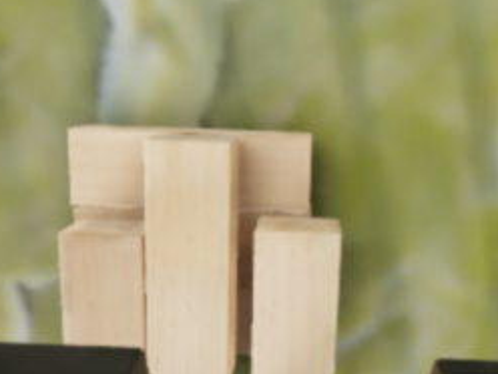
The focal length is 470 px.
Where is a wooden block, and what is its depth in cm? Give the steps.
Pixel: (290, 264)
Opposite edges: (253, 328), (337, 332)
Span in the image = sqrt((337 - 253)^2 + (332 - 328)^2) = 84 px
Physical span ≈ 2.4 cm
Depth = focal length * physical span / span in the image = 470 * 2.4 / 84 = 13.4 cm
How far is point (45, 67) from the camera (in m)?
0.15
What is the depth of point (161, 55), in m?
0.15
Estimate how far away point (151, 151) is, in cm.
12.8
